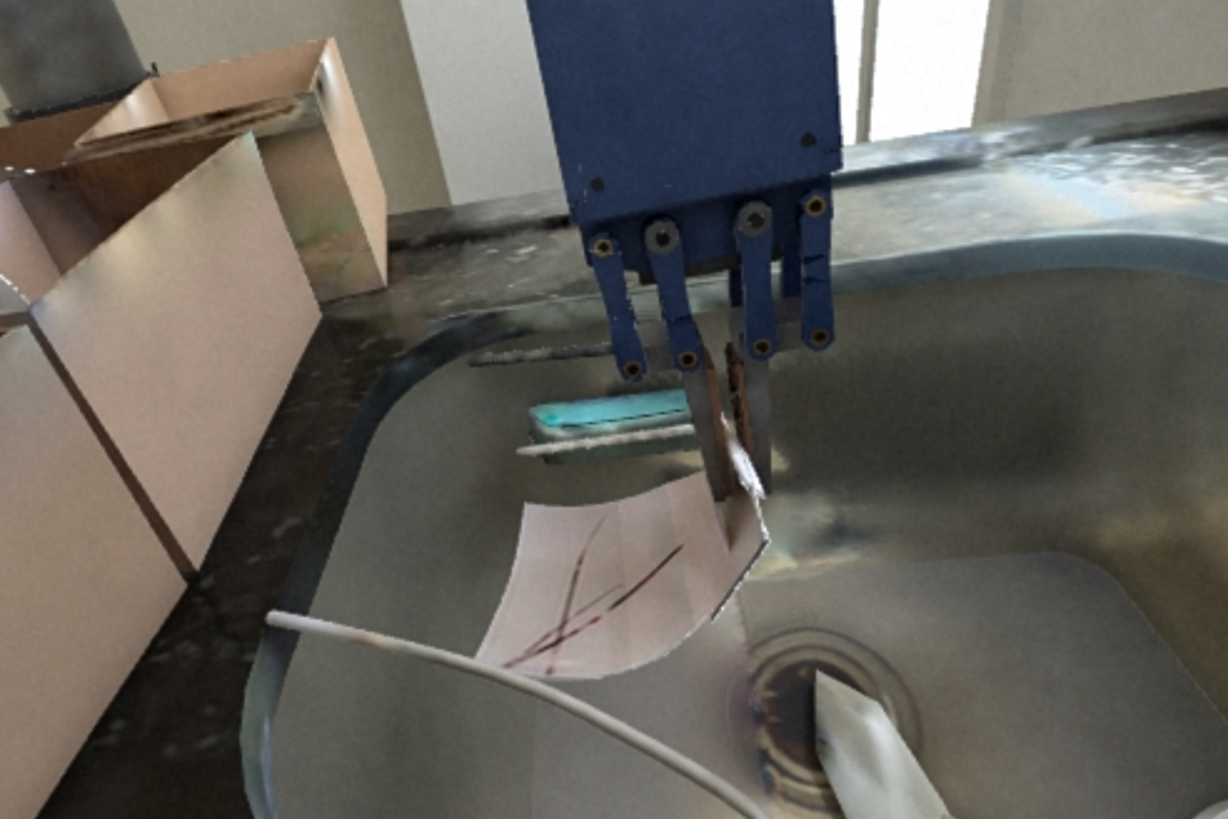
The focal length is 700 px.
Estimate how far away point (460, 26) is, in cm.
182.2
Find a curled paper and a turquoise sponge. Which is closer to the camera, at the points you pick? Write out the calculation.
Curled paper: pixel (605, 595), depth ≈ 26.6 cm
Turquoise sponge: pixel (677, 415), depth ≈ 38.4 cm
Compare the depths: 26.6 < 38.4
Answer: curled paper
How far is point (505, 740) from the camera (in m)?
0.366
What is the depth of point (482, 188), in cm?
205.5
